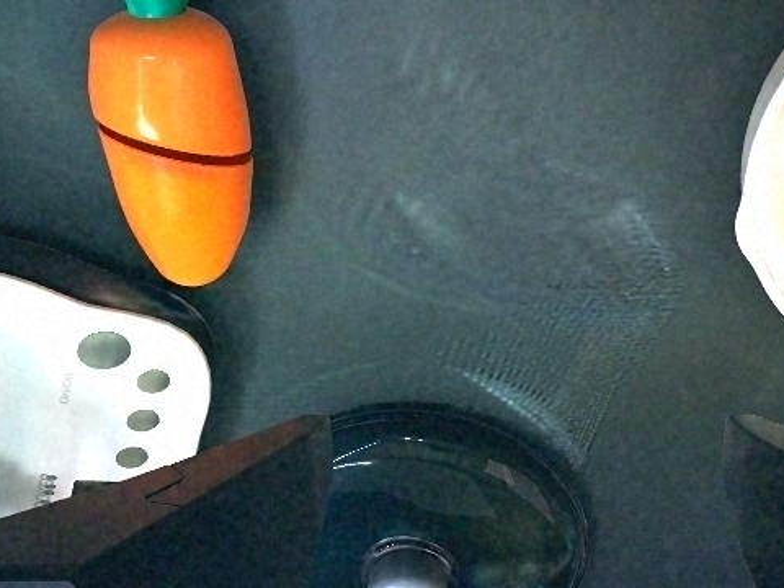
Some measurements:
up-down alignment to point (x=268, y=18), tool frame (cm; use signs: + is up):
4.4
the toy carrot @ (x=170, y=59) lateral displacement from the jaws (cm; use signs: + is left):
7.8
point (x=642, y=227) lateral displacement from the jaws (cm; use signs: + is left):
-3.3
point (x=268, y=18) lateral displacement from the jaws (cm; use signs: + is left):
6.3
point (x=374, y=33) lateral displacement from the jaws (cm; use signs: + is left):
3.7
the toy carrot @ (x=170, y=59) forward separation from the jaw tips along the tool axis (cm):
9.2
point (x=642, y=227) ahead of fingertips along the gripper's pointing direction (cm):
13.3
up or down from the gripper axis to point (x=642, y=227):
down
